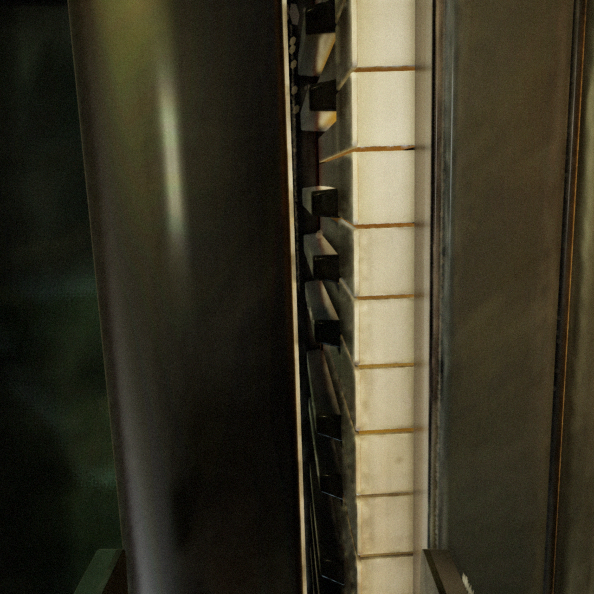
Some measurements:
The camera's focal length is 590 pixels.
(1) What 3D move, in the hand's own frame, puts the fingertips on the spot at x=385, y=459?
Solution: Right: 37 millimetres / up: 13 millimetres / forward: 35 millimetres.
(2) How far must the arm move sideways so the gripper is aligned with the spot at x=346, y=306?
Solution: Right: 24 millimetres.
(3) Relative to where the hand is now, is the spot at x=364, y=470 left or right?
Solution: Right.
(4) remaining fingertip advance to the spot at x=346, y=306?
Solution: About 54 millimetres.
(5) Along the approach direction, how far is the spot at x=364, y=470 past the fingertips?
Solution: About 35 millimetres.
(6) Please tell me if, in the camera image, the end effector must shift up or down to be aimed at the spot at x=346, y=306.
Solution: Up.
